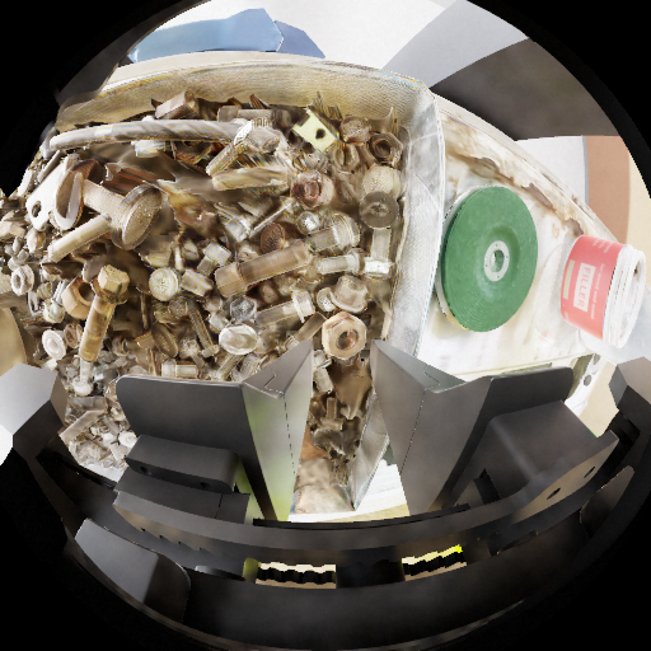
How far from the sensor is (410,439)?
2.61 inches

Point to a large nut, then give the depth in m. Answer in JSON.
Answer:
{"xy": [359, 333], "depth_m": 0.115}

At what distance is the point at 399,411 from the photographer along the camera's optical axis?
0.074 metres

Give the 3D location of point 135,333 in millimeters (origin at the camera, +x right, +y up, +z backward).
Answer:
(-103, -4, -111)

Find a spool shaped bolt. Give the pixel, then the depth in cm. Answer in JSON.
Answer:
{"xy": [131, 209], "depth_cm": 6.0}

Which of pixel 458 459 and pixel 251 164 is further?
pixel 251 164

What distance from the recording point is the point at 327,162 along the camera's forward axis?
0.094 metres

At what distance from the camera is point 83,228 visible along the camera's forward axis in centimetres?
6.0

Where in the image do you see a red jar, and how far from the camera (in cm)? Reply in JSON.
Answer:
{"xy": [589, 280], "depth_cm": 13.9}

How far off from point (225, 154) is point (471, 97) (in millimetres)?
274

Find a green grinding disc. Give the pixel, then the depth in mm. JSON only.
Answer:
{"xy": [474, 295], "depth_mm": 139}

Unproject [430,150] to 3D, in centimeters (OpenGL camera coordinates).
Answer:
(4.1, 6.8, -7.6)

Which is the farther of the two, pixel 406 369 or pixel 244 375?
pixel 244 375

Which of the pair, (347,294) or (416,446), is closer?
(416,446)

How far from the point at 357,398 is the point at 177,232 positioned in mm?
125

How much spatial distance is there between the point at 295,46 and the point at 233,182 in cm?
79.6

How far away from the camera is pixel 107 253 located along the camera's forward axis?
0.077m

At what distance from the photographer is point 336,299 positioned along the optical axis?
0.371ft

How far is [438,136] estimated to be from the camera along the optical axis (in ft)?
0.223

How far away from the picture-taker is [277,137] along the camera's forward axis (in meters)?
0.068

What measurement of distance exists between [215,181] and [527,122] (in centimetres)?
32.3
